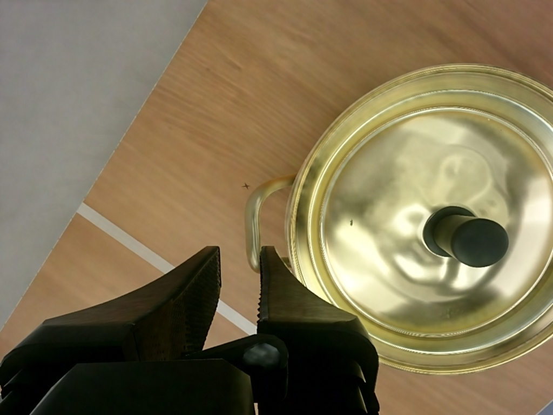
### the spot at (35, 78) less than 0.095 meters from the end effector fingertips
No

### Robot self-check: advance 0.1 meters in gripper direction; still short of the spot at (316, 41)?
Yes

### how far should the hand go to the side and up or down to be in front of the spot at (316, 41)
Right by 0.048 meters, then up by 0.124 meters

### Is the gripper currently to the right of the spot at (502, 201), so that it must move left?
No

### Determine the vertical component, in the gripper camera image, of the spot at (502, 201)'s offset from the gripper's pointing line.
Up by 0.024 meters

